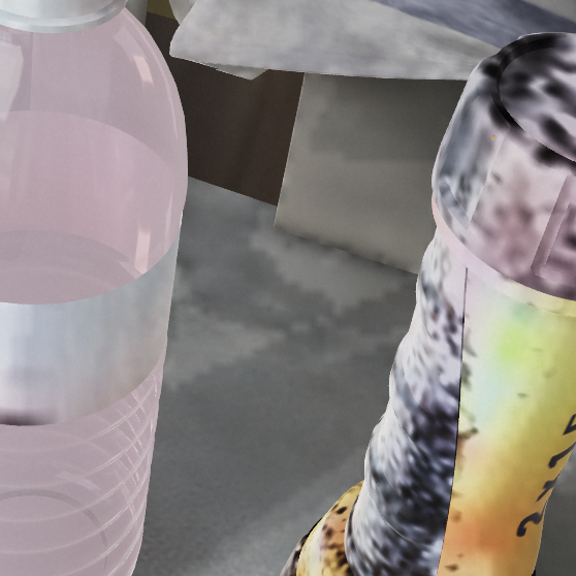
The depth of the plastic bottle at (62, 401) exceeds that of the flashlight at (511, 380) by 4.0 centimeters.
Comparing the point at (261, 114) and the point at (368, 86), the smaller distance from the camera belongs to the point at (368, 86).
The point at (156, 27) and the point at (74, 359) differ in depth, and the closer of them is the point at (74, 359).
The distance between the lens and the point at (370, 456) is 29.8 centimeters.
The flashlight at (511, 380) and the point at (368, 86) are 20.9 centimeters apart.
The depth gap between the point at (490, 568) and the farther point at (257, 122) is 140.8 centimeters.
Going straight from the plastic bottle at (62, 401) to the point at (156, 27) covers 155.2 centimeters.
